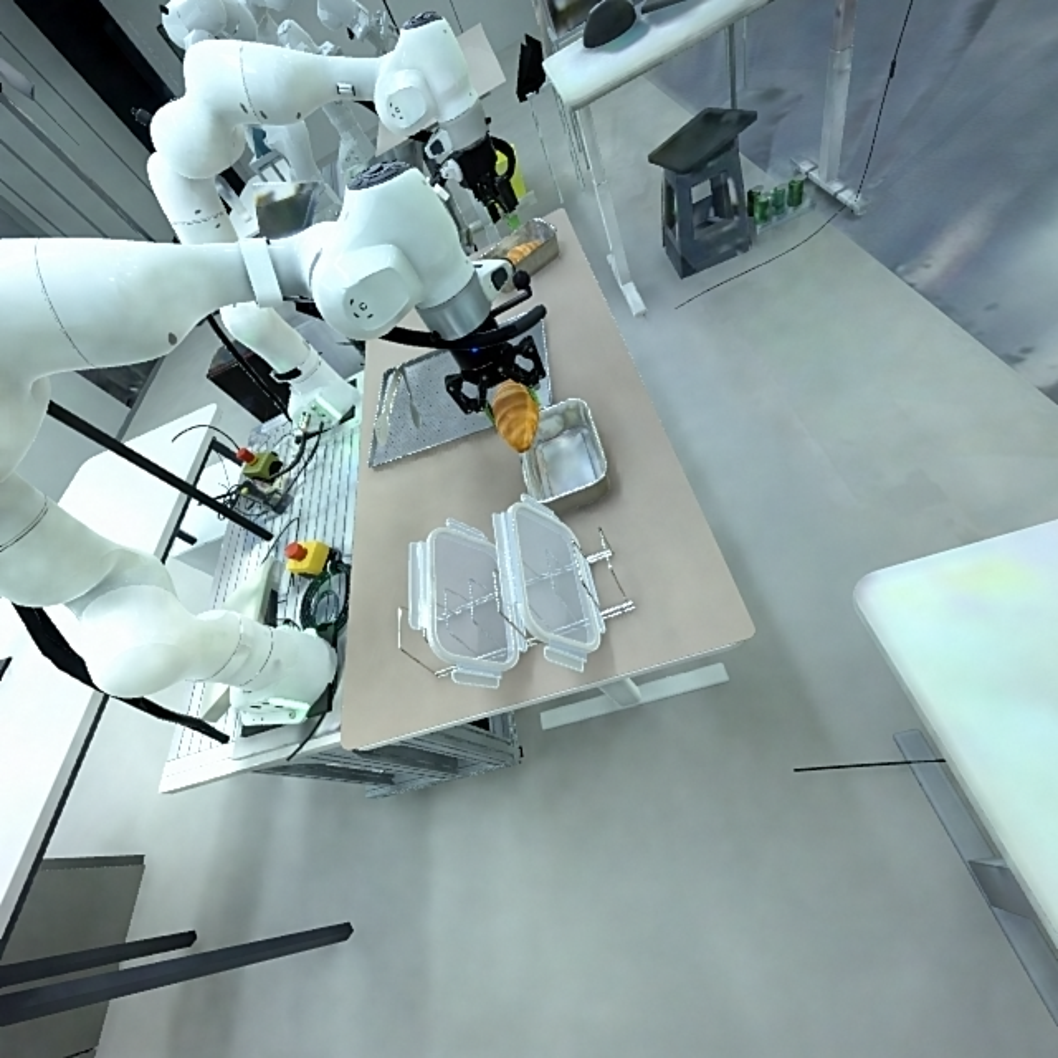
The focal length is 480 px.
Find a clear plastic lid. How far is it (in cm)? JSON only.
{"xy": [526, 579], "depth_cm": 54.8}
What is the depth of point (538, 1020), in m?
1.100
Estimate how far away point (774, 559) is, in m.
1.428
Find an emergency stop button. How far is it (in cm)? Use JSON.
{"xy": [309, 559], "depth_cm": 105.7}
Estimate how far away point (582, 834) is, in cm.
125.5
